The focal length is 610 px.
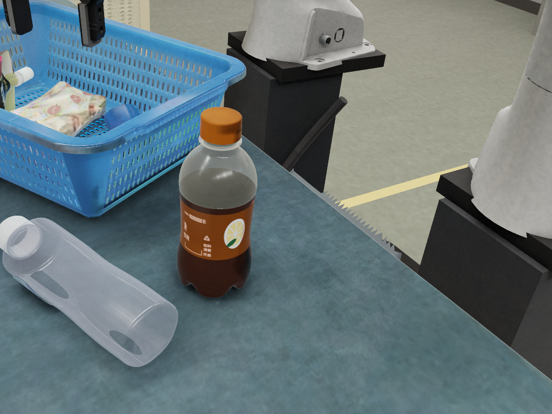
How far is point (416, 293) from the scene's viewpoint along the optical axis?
53.8 centimetres

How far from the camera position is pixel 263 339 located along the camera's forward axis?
47.5 cm

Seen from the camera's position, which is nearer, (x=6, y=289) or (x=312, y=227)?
(x=6, y=289)

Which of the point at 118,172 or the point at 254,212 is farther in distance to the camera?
the point at 254,212

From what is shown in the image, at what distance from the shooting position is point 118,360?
0.444m

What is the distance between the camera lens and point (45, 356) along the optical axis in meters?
0.441

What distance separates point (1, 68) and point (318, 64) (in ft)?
1.458

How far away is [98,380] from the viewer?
1.403ft

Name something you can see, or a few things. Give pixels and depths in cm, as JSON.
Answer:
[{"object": "blue basket", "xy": [95, 166], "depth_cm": 53.0}, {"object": "clear water bottle", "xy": [115, 301], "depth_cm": 42.3}, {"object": "cola bottle", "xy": [226, 245], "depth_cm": 47.9}]

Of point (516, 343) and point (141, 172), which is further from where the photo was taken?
point (516, 343)

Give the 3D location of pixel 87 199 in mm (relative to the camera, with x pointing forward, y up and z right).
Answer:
(557, 7, -173)

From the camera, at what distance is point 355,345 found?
479 mm

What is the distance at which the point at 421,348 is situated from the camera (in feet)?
1.584

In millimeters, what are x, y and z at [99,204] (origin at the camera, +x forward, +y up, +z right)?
(568, 2, -165)

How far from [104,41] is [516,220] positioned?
0.521 meters

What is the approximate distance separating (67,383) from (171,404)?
0.075 meters

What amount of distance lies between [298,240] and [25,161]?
10.48 inches

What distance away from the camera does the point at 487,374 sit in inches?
18.38
